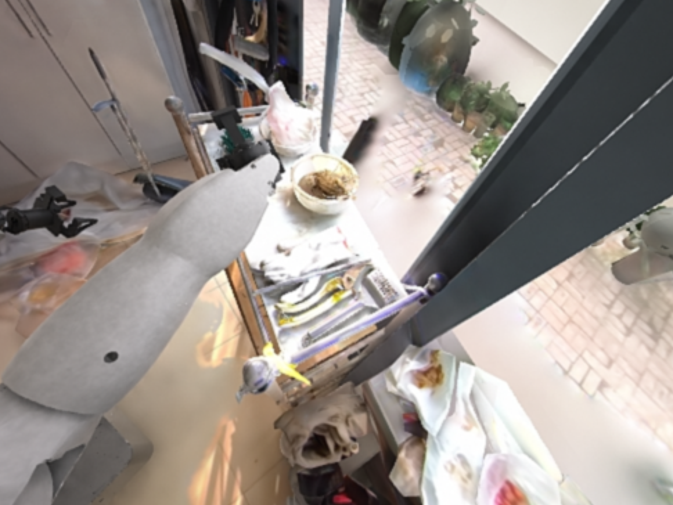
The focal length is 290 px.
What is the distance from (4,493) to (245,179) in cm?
33.3

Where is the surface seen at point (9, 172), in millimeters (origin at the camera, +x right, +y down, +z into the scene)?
(-1675, -442, 1744)

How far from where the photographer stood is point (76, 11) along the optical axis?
52.73 inches

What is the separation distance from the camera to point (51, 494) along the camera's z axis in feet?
1.10

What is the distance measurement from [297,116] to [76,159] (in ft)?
6.07

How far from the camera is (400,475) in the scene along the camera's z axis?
50.6cm

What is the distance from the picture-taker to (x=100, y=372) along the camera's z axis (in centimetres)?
31.1

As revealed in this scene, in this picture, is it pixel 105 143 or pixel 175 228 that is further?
pixel 105 143

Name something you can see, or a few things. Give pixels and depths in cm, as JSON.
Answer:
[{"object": "beige cloth bag", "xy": [306, 432], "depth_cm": 80.2}, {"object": "crumpled plastic bag", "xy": [297, 127], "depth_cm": 65.7}, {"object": "pink plastic bag", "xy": [61, 263], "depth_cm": 162.2}]

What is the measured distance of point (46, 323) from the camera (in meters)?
0.32

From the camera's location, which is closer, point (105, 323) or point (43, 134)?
point (105, 323)

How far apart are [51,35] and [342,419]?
194.3cm

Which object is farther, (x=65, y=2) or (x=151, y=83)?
(x=151, y=83)

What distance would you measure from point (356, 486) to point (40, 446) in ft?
2.46

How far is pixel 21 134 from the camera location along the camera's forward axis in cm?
162.8

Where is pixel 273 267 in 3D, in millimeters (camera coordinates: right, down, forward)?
(-102, 22, 532)

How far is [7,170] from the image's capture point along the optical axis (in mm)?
1735

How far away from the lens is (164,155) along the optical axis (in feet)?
6.91
